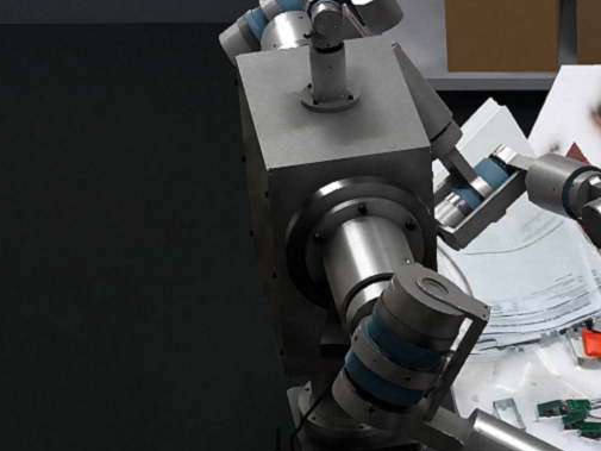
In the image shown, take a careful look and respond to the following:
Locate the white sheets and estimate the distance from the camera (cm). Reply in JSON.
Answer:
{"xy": [559, 320], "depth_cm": 345.7}

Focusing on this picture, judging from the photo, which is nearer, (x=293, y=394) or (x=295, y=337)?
(x=295, y=337)

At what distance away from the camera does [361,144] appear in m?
2.742

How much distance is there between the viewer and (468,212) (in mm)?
3239

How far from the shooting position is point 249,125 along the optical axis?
2874 mm

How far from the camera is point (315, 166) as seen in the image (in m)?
2.720

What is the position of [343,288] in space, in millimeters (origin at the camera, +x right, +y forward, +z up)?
(45, 2628, -66)

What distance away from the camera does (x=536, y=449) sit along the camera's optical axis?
257.2cm

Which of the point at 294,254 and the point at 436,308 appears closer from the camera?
the point at 436,308

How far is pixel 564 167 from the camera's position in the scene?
10.259 feet

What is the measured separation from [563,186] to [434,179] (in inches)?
27.14

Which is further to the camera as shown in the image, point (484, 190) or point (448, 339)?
point (484, 190)

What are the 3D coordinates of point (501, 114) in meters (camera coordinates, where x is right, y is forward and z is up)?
(0.313, 3.935, 0.172)

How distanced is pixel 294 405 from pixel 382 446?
14.2 centimetres

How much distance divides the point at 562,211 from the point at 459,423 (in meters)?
0.587

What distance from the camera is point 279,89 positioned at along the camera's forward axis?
286.1 centimetres

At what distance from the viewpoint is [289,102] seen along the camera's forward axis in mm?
2833

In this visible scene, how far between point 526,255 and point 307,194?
0.910 metres
